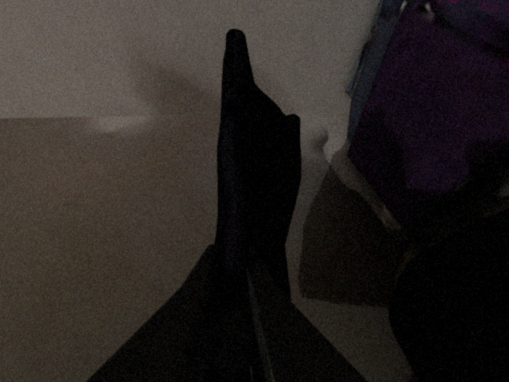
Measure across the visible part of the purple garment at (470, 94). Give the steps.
Real span ≈ 19.0 cm
Opposite edges: (407, 3), (508, 150)
Span in the image = √((508 - 407)² + (150 - 3)²) = 178 px
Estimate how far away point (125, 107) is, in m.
0.576
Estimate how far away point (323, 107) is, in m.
0.533
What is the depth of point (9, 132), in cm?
60.8
